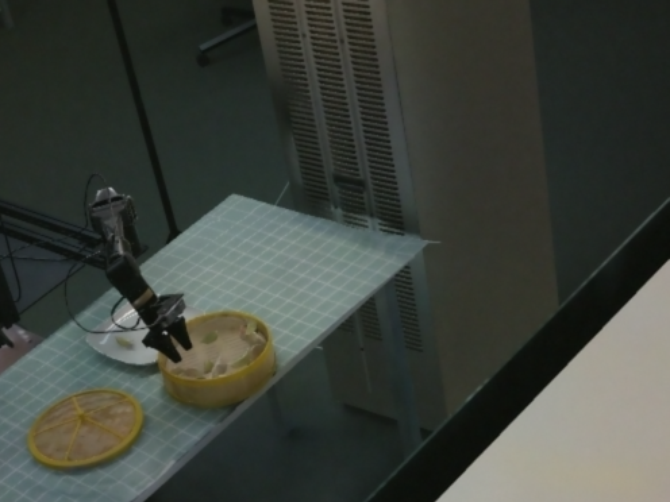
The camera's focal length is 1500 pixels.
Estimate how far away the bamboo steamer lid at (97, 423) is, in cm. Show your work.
Actual size: about 26.0 cm
Endpoints: (32, 457), (139, 403)
Apparent size = sqrt((139 - 32)^2 + (457 - 403)^2) = 120 px
Depth = focal length * actual size / apparent size = 1500 * 26.0 / 120 = 325.0 cm
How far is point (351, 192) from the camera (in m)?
3.817
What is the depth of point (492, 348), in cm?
417.7
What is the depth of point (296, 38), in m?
3.619
